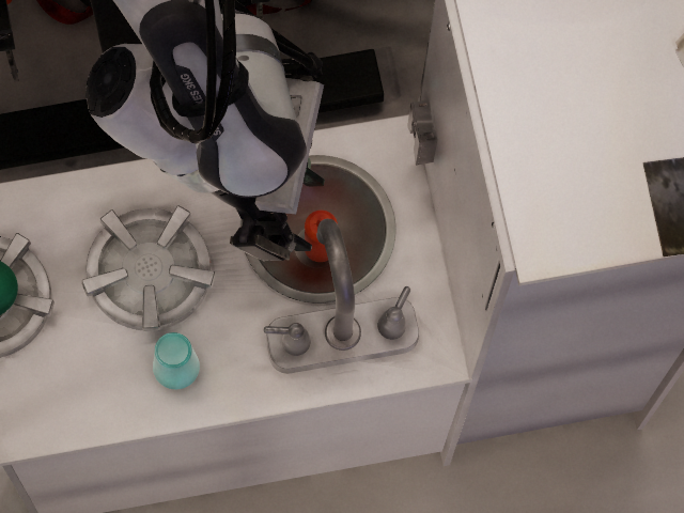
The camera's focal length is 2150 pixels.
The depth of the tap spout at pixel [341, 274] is 2.11 meters.
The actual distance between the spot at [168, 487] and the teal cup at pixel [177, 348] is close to 0.38 meters.
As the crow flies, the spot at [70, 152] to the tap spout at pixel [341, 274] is 0.75 meters.
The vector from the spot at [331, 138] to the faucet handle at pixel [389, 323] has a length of 0.23 meters.
